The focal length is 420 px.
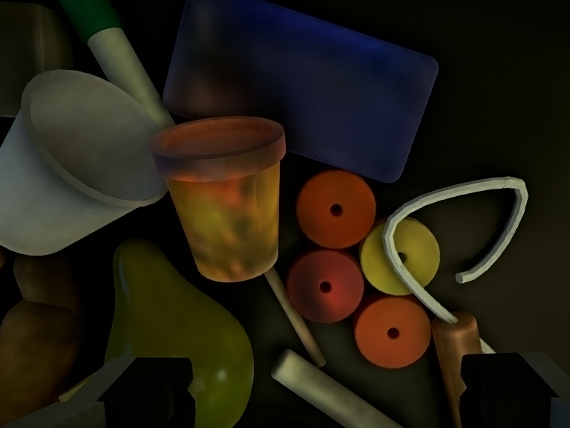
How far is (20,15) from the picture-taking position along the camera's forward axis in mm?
175

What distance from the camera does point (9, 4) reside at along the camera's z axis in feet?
0.57

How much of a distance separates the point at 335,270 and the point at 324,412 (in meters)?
0.07

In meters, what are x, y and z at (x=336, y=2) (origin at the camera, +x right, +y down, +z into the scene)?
(0.023, -0.092, 0.183)

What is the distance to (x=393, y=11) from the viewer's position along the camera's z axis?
18.1 centimetres

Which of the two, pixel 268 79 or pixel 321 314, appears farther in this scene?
pixel 321 314

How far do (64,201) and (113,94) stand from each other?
51 mm

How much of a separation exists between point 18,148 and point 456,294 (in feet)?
0.62

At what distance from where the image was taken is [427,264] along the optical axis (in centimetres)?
18.7

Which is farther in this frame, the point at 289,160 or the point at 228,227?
the point at 289,160

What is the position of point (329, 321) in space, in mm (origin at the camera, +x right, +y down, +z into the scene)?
(21, 50, 197)

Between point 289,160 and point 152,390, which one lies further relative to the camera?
point 289,160

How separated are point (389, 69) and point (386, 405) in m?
0.16

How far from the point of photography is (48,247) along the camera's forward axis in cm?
18.0

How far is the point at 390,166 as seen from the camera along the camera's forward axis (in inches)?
6.94

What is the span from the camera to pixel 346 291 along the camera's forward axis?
0.634 ft

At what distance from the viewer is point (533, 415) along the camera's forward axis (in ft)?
0.21
